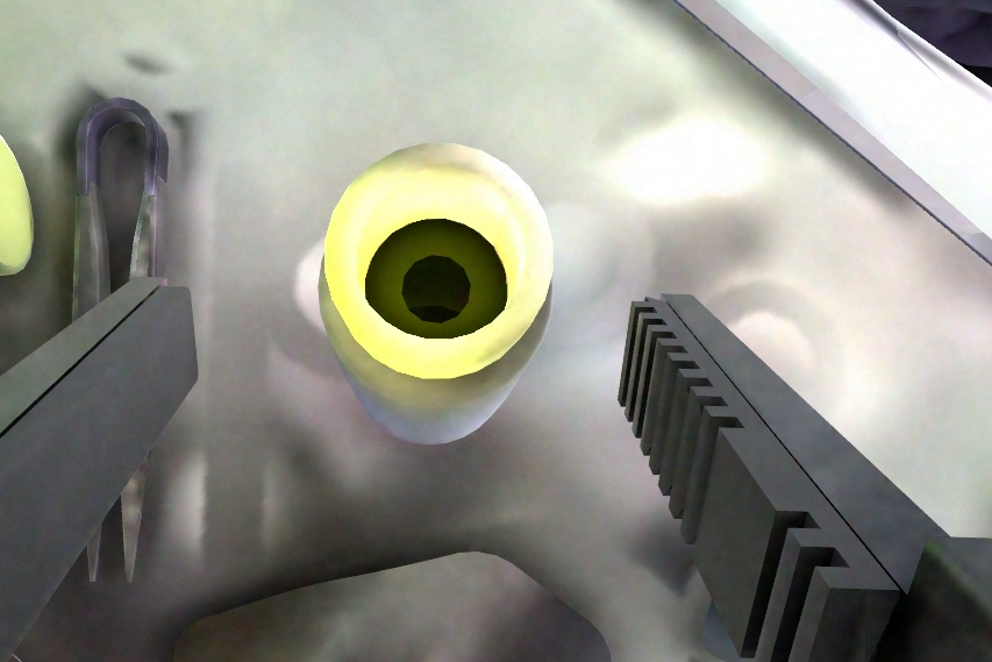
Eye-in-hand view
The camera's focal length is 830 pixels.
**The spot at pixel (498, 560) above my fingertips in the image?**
no

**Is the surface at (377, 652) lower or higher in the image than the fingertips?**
lower

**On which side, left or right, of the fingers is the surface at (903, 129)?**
right

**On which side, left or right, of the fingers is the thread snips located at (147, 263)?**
left

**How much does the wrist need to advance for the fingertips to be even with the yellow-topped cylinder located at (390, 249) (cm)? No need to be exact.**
2 centimeters

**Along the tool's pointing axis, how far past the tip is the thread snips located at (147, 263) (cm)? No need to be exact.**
10 centimeters

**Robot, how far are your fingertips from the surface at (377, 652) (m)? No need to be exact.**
0.10 meters

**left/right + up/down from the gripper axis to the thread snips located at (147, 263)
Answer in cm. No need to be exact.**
left 7 centimeters, down 2 centimeters

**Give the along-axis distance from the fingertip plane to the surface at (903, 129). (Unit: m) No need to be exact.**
0.14 meters

